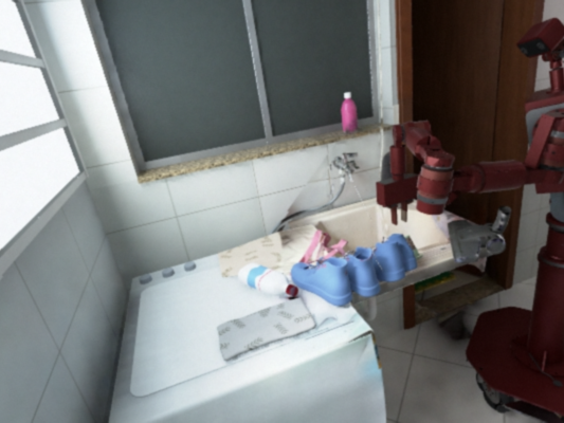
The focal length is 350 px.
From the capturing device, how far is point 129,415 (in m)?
0.772

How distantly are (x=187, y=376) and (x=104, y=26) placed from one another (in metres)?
1.198

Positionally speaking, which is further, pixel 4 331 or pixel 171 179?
pixel 171 179

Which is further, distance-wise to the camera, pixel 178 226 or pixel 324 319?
pixel 178 226

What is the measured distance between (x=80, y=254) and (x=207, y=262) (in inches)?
17.49

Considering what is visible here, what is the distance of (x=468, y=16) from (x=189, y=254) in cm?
193.1

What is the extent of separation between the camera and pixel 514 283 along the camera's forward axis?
222.4cm

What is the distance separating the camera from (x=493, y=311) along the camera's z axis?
1717 millimetres

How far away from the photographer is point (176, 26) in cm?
133.0

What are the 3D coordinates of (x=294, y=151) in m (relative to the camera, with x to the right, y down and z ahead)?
(0.055, -0.254, 1.483)

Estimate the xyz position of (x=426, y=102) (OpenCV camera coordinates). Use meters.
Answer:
(0.952, -0.719, 2.251)

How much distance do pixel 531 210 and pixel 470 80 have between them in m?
0.870

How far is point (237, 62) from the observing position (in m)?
1.431

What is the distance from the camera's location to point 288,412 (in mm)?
830

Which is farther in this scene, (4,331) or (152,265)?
(152,265)

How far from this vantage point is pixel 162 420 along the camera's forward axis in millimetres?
754

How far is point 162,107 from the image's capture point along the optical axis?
4.598 feet

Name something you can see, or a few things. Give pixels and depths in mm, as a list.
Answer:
- white bottle (256, 272): 1121 mm
- grey cloth (271, 329): 925 mm
